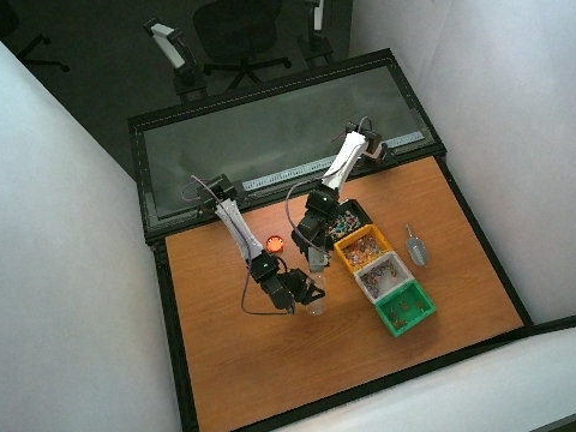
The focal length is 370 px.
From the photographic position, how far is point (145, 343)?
3.856ft

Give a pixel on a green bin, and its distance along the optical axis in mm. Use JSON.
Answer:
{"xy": [414, 315], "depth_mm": 1239}

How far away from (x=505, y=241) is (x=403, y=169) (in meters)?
0.46

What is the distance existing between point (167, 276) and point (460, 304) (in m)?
1.07

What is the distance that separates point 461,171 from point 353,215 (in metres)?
0.47

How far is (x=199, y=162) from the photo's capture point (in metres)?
1.56

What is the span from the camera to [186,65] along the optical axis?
1.64 m

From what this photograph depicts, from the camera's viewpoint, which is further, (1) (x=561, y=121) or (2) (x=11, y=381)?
(1) (x=561, y=121)

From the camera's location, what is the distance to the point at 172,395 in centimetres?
124.7

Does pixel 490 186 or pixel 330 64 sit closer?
pixel 490 186

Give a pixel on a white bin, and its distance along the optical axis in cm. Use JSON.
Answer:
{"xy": [385, 282], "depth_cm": 129.1}

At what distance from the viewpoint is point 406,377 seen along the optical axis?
1852mm

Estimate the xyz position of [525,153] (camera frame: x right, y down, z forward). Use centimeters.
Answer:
(69.7, -18.6, 105.0)

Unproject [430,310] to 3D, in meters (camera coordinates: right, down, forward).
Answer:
(0.460, 0.304, 1.174)

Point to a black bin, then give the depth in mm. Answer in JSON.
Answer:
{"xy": [360, 211], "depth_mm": 1358}

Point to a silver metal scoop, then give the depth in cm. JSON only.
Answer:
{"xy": [415, 249], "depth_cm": 132.9}

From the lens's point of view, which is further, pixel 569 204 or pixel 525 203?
pixel 525 203

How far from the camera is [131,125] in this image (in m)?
1.67

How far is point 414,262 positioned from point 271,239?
0.52 metres

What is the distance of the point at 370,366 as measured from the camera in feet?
3.92

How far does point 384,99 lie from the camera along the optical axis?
1618 millimetres

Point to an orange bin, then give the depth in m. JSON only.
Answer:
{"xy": [383, 245], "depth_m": 1.312}
